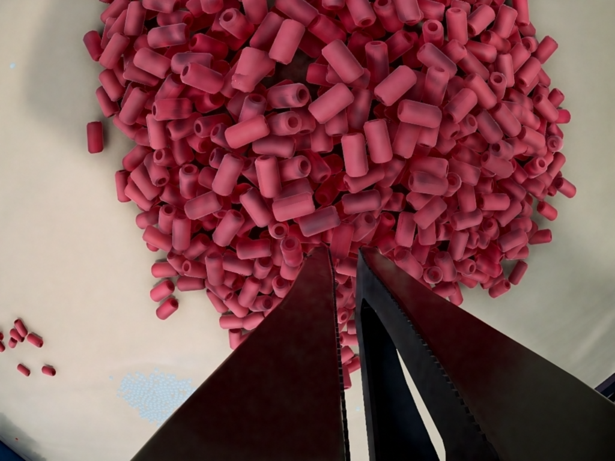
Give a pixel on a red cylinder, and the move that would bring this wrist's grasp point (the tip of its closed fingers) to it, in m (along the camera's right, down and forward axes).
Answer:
(476, 26), offset (0.037, -0.066, -0.019)

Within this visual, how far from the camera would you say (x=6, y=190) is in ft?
0.295

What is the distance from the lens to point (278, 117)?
7.0cm

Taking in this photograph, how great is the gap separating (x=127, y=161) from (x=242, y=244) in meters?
0.047

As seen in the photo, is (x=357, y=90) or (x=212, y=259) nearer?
(x=357, y=90)

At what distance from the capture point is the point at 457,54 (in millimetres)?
65

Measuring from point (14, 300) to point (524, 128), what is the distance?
0.247 meters

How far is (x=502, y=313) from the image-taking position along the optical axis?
12.6 cm

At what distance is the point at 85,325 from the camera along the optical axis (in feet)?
0.395

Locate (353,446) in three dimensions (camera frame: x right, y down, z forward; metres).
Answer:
(0.031, 0.146, 0.172)

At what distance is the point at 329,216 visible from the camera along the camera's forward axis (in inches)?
3.10

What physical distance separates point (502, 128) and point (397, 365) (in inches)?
2.82

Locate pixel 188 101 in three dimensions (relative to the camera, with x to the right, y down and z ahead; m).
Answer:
(-0.032, -0.035, 0.074)

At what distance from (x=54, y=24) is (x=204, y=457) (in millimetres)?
132

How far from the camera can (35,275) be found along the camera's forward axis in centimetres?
10.8

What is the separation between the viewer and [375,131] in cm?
7.0

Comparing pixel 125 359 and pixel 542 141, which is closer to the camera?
pixel 542 141

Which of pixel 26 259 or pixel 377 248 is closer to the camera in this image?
pixel 377 248
